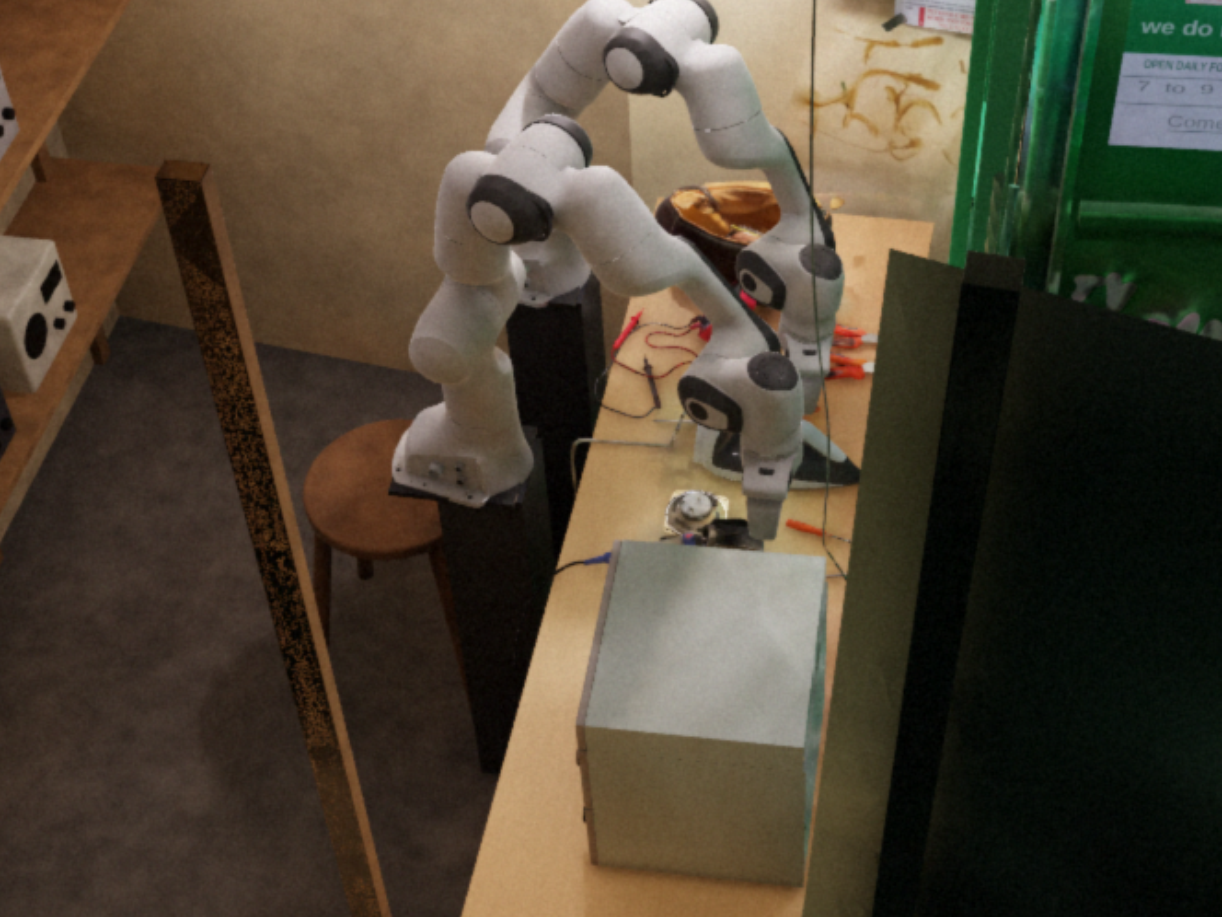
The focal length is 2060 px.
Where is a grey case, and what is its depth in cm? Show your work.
Position in the image: (740, 750)
Edges: (682, 874), (717, 548)
Size in pixels = √((717 − 682)² + (874 − 548)²) = 328 px
Actual size ≈ 43.5 cm
Distance from the camera = focal length × actual size ÷ size in pixels = 2060 × 43.5 ÷ 328 = 273.2 cm
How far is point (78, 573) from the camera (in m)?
4.163
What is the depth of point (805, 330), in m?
3.207
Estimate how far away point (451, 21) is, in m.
3.791
